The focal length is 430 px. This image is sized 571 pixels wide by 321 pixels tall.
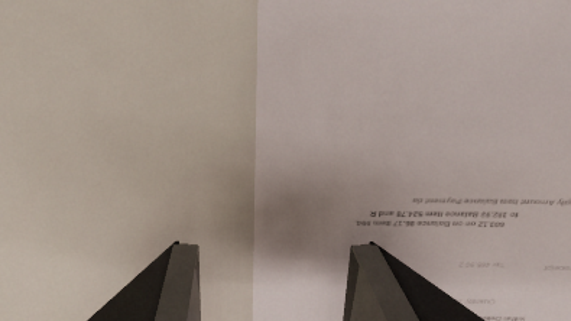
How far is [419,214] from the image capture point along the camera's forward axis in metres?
0.122

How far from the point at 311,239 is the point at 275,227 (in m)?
0.011

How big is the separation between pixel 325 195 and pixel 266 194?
0.016m

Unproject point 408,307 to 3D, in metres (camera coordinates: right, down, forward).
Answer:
(0.023, 0.028, 0.087)

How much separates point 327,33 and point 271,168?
0.037 meters

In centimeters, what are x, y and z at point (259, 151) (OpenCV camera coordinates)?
(-0.7, -0.3, 11.1)

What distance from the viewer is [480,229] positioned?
0.126 meters

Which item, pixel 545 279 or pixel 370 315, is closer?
pixel 370 315

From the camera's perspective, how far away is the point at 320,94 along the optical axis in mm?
107

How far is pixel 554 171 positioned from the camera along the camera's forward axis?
0.120 meters

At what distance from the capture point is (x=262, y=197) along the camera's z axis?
0.116 meters

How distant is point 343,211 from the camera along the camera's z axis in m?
0.120

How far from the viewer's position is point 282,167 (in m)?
0.113

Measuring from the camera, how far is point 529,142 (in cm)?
11.7

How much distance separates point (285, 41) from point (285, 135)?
0.024 meters

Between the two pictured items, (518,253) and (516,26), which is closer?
(516,26)

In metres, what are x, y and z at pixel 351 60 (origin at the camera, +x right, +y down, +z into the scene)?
(0.016, -0.024, 0.104)

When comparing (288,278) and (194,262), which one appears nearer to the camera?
(194,262)

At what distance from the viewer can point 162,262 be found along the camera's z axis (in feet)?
0.312

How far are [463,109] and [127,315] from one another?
3.59 inches

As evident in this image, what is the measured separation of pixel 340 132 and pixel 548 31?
0.053 meters
